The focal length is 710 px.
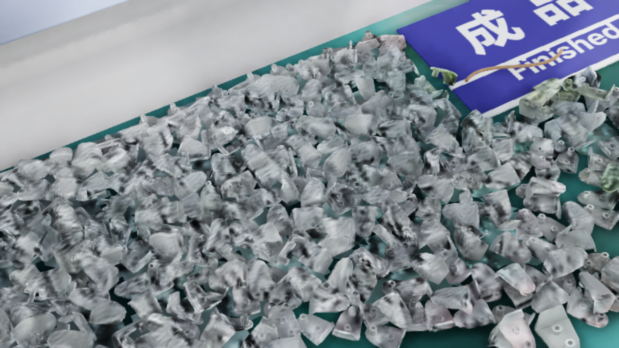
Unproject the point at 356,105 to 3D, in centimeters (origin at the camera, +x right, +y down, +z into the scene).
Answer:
(4.1, -6.0, 61.5)

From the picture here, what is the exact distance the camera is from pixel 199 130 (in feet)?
2.007

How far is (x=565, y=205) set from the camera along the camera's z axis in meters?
0.525

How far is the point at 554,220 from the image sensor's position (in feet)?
1.716

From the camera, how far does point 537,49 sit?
2.179 feet

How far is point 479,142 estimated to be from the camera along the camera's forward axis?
571 millimetres

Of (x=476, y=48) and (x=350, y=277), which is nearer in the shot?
(x=350, y=277)

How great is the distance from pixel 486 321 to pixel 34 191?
14.24 inches

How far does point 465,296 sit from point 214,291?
0.574ft

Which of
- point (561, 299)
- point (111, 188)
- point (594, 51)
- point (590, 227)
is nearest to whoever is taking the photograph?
point (561, 299)

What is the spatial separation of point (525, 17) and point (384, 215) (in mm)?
298

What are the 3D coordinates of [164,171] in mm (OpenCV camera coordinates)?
(-118, -2, 577)

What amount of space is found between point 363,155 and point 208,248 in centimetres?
14.6

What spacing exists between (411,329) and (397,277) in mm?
47

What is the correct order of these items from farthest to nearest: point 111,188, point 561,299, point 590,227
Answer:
point 111,188 > point 590,227 > point 561,299

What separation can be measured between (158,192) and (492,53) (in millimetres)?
334

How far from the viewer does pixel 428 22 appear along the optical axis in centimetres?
70.8

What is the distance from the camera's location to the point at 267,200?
54.6 cm

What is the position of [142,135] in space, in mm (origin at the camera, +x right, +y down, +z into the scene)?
(-144, -33, 610)

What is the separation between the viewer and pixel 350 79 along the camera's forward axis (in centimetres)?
63.7

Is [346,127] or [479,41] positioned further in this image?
[479,41]

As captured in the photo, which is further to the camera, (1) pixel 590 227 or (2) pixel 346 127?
(2) pixel 346 127

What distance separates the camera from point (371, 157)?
0.567 metres
